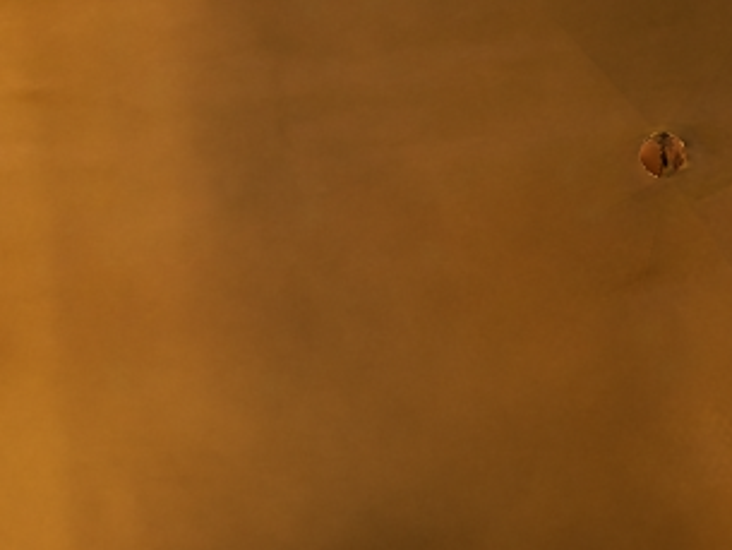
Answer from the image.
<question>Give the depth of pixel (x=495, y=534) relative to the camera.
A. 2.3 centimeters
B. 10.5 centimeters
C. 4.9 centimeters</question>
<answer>B. 10.5 centimeters</answer>
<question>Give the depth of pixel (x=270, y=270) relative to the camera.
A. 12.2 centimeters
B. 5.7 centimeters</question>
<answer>A. 12.2 centimeters</answer>
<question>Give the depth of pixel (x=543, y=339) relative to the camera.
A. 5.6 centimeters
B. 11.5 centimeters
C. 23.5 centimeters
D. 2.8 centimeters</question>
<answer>B. 11.5 centimeters</answer>
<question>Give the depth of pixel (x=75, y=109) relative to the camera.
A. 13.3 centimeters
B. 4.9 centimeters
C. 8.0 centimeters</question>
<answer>A. 13.3 centimeters</answer>
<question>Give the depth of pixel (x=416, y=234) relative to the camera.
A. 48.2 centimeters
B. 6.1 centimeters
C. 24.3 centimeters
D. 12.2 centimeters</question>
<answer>D. 12.2 centimeters</answer>
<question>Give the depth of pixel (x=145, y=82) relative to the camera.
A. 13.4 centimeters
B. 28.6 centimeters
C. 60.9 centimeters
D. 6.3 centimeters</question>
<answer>A. 13.4 centimeters</answer>
